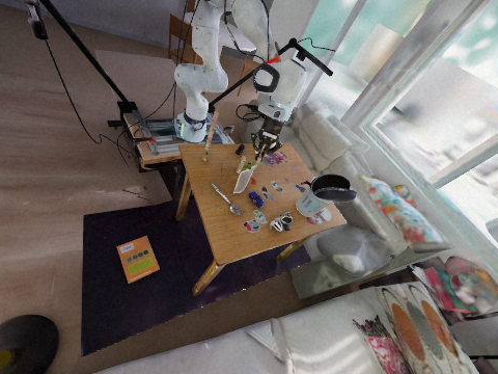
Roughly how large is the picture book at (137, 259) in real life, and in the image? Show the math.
Actual size ~ 19.3 cm
Endpoints: (130, 241), (144, 276)
Size in the image = sqrt((144 - 130)**2 + (276 - 241)**2) = 38 px
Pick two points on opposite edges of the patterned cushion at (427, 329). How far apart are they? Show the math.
Actual size ~ 29.1 cm
Endpoints: (400, 347), (444, 319)
Size in the image = sqrt((444 - 400)**2 + (347 - 319)**2) = 52 px
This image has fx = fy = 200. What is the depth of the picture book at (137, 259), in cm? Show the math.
Depth = focal length * actual size / size in the image = 200 * 19.3 / 38 = 101.6 cm
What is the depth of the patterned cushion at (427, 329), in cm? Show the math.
Depth = focal length * actual size / size in the image = 200 * 29.1 / 52 = 111.9 cm
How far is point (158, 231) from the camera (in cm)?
110.5
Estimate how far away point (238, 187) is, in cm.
72.9
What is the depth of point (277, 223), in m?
0.716
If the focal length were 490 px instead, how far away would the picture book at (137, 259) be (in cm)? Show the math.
Depth = focal length * actual size / size in the image = 490 * 19.3 / 38 = 248.9 cm
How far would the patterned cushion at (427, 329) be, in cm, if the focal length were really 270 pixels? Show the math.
Depth = focal length * actual size / size in the image = 270 * 29.1 / 52 = 151.1 cm
